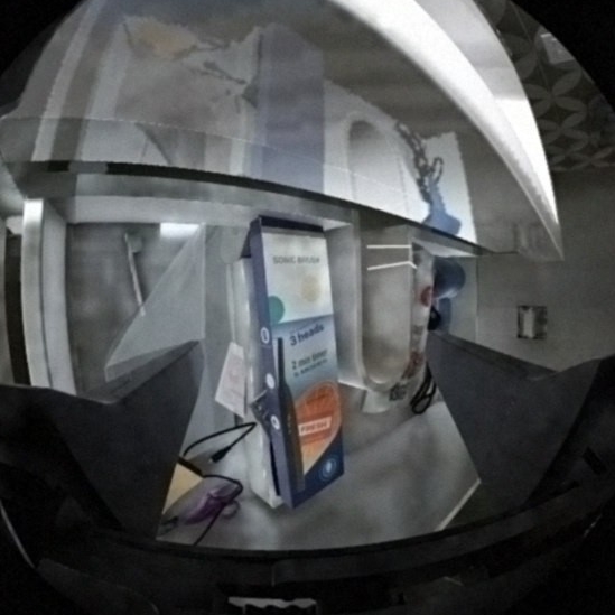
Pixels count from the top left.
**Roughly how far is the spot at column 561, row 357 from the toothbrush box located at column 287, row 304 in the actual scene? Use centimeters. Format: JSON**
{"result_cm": 144.1}

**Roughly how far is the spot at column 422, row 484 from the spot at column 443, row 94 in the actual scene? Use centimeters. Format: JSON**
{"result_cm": 41.2}

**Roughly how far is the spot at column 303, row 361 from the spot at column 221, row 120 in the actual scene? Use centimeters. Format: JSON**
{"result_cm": 23.4}

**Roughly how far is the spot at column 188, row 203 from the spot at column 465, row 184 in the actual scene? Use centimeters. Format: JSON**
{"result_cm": 18.7}

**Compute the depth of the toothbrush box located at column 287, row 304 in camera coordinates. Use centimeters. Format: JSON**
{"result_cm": 27.8}

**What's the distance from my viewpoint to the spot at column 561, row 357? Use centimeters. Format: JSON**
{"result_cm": 106.4}

